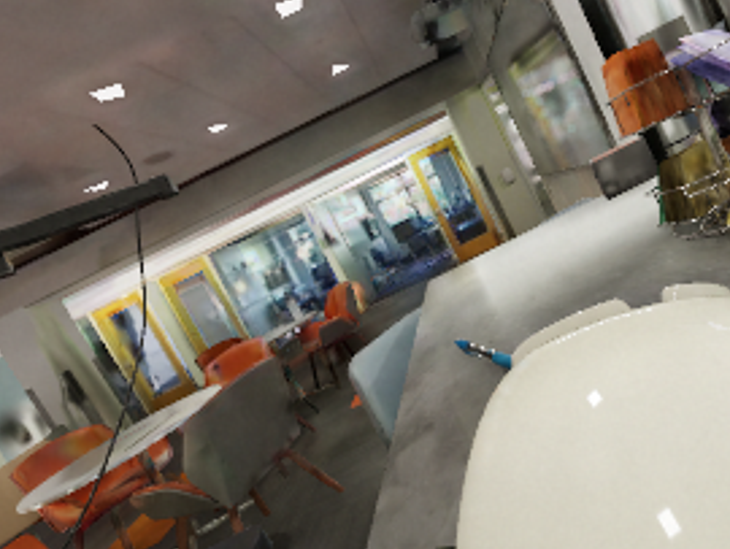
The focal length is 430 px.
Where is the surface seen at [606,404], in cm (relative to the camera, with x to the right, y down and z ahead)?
(4.9, 2.5, 7.6)

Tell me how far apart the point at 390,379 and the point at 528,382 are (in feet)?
3.04

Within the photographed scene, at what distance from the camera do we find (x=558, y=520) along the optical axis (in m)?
0.07

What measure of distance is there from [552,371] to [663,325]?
0.03 metres

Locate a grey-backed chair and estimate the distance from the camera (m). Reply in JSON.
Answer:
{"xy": [212, 423], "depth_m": 1.972}

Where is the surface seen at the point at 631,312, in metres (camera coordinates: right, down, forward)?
(0.068, 0.009, 0.092)

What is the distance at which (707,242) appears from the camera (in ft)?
1.15

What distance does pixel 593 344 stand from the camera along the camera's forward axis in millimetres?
89

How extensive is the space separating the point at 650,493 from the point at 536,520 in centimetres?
2.2

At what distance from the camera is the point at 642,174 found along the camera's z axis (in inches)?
29.90

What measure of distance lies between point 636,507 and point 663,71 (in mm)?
435

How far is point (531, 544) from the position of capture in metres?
0.08

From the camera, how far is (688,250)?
35.8 centimetres

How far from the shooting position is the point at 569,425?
0.08 meters

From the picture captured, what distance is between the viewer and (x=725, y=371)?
0.219 feet
